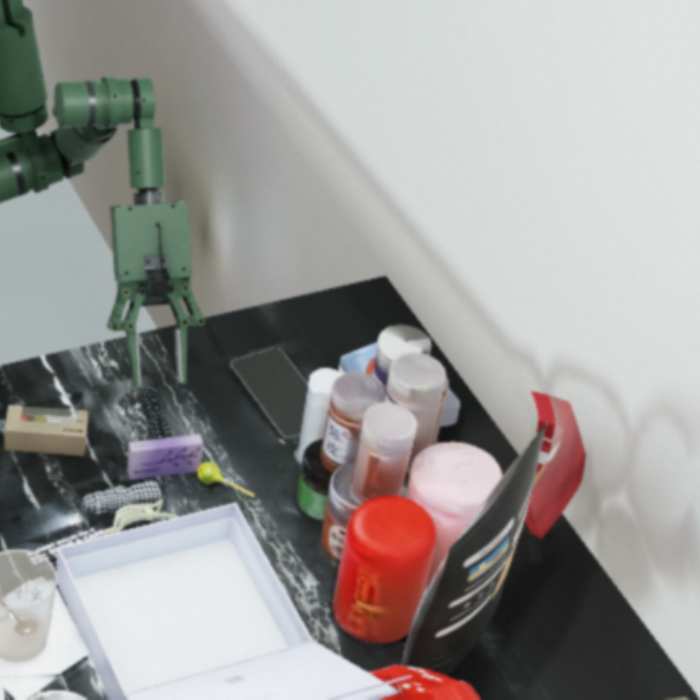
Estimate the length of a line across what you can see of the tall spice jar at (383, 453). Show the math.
Physical size ≈ 5.9 cm
Edges: (358, 448), (409, 459)
Size in the image = √((409 − 358)² + (459 − 448)²) = 52 px
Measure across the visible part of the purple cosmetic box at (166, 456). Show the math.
Physical size ≈ 9.3 cm
Edges: (128, 461), (202, 452)
Size in the image = √((202 − 128)² + (461 − 452)²) = 75 px
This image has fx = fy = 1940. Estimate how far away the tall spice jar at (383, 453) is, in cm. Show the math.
Distance from the camera = focal length × physical size / size in the image = 1940 × 5.9 / 52 = 220.1 cm
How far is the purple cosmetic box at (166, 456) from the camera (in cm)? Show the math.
Distance from the camera = focal length × physical size / size in the image = 1940 × 9.3 / 75 = 240.6 cm
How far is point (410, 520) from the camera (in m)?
2.173
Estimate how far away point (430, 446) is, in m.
2.248
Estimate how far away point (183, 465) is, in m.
2.408
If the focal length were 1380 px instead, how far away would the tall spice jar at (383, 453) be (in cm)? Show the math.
Distance from the camera = focal length × physical size / size in the image = 1380 × 5.9 / 52 = 156.6 cm
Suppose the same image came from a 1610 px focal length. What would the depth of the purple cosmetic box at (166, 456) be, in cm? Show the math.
Distance from the camera = focal length × physical size / size in the image = 1610 × 9.3 / 75 = 199.6 cm
